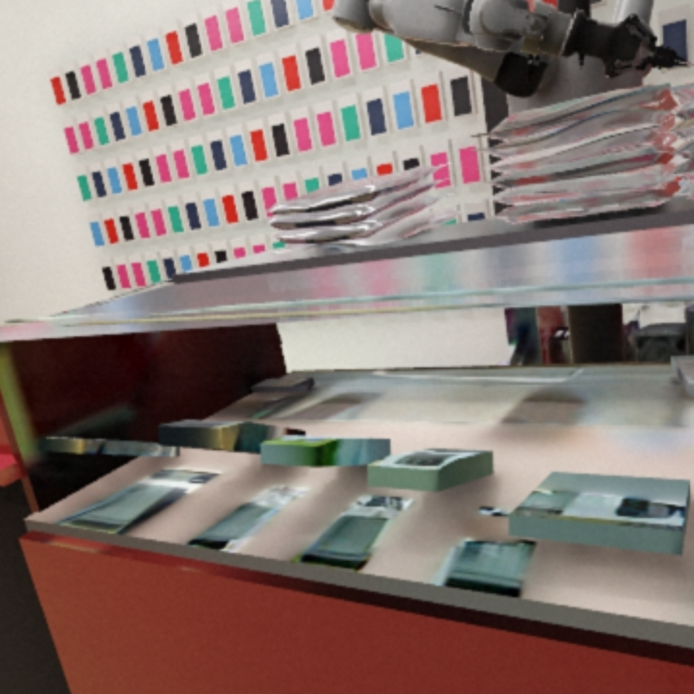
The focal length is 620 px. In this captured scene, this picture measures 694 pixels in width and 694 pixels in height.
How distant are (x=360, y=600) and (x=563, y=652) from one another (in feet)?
0.48

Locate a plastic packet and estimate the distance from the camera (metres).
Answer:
(323, 202), 0.804 metres

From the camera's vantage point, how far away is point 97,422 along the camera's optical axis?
75.6cm

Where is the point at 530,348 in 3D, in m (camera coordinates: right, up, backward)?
(0.788, -0.008, -2.634)

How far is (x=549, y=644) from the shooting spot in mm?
379

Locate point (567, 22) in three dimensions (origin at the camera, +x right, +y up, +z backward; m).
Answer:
(0.344, 0.506, -0.958)

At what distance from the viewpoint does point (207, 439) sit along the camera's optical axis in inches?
22.81

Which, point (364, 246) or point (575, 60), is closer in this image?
point (364, 246)

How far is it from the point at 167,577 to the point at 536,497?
32.9 cm

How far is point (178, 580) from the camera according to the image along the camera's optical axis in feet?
1.80

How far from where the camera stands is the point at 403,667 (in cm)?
44.7

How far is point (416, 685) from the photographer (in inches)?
17.52

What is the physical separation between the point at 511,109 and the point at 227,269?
0.86 m

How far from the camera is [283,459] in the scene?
1.759ft

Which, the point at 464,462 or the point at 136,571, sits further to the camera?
the point at 136,571

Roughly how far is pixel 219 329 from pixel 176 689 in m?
0.49

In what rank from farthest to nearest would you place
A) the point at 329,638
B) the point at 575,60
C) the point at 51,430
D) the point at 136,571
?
the point at 575,60, the point at 51,430, the point at 136,571, the point at 329,638

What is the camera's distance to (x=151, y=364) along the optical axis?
2.726ft
